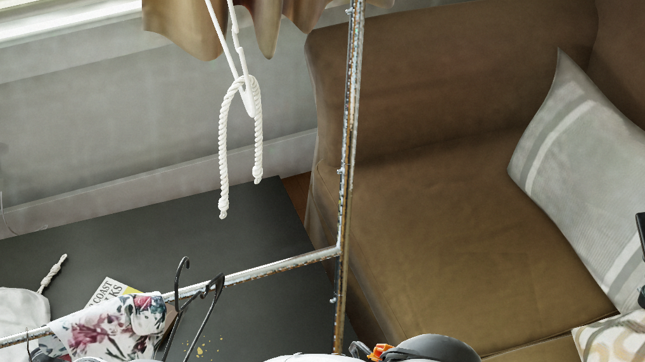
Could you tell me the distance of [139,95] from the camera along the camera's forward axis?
3.448 meters

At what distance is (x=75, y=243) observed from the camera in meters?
3.066

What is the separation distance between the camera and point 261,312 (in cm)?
295.3

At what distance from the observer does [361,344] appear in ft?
5.617

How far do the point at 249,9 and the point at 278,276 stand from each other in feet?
2.047

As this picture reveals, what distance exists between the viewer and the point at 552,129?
3.130 meters

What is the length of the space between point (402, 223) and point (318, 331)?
35.7 centimetres

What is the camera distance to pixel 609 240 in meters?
2.998

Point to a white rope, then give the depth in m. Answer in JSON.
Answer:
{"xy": [222, 151], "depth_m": 2.134}

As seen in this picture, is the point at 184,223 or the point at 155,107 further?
the point at 155,107

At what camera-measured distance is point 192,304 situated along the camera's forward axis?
2.962 metres

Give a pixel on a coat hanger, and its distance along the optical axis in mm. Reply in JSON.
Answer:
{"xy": [250, 106], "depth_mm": 2051}

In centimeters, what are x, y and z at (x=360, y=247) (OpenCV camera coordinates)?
(8.4, 14.8, 309.9)

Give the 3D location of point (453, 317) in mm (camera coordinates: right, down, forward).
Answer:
(274, 286, 2933)

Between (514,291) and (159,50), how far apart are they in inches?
41.02

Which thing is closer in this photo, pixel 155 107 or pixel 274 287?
pixel 274 287

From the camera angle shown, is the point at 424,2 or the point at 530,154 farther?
the point at 424,2

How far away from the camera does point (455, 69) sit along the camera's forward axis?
10.417ft

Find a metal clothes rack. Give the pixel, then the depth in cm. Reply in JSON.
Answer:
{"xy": [344, 206], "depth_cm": 243.8}

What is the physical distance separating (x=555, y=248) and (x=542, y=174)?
6.74 inches
